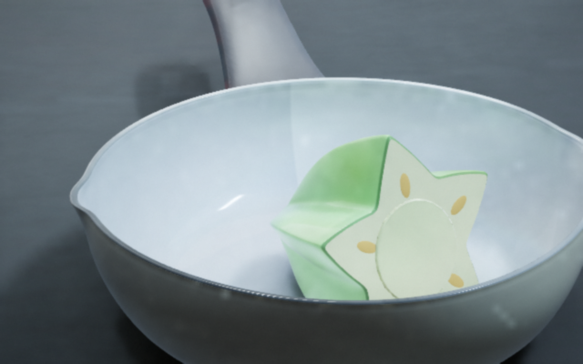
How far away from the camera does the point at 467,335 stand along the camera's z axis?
1.106ft

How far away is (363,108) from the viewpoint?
43.7 cm

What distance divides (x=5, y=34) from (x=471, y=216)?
9.08 inches

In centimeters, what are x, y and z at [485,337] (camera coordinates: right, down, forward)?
(4.0, 3.2, 34.1)

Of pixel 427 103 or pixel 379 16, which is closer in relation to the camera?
pixel 427 103

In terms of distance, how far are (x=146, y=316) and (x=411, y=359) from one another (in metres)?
0.058

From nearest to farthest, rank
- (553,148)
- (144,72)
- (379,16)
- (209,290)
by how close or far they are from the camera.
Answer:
(209,290) < (553,148) < (144,72) < (379,16)

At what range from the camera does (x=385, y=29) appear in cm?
55.5

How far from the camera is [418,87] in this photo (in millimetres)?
430

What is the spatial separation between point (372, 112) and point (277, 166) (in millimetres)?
29

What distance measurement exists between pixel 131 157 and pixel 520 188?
9.7 cm

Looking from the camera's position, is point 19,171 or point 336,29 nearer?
point 19,171

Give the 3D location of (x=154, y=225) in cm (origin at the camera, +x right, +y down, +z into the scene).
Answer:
(-3.4, 1.1, 41.2)

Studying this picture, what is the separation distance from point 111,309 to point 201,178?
49 mm

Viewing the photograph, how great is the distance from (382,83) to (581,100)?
0.094m

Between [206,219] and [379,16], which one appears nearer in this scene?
[206,219]

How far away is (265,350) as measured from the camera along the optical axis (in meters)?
0.336

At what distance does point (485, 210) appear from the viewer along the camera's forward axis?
421mm

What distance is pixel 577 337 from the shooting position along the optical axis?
0.382 metres

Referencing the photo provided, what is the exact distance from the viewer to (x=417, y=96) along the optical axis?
0.431 meters

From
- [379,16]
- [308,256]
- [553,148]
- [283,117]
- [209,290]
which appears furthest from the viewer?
[379,16]

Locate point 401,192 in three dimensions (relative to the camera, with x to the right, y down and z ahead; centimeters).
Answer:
(2.4, 0.2, 36.5)

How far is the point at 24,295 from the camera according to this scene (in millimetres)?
400
